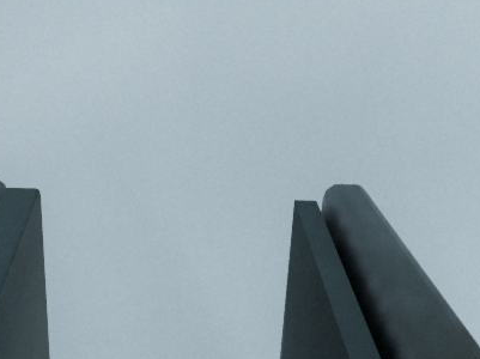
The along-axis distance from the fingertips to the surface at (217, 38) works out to 8.3 centimetres.
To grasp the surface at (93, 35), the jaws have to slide left.
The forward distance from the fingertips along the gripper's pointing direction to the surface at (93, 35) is 8.1 centimetres.
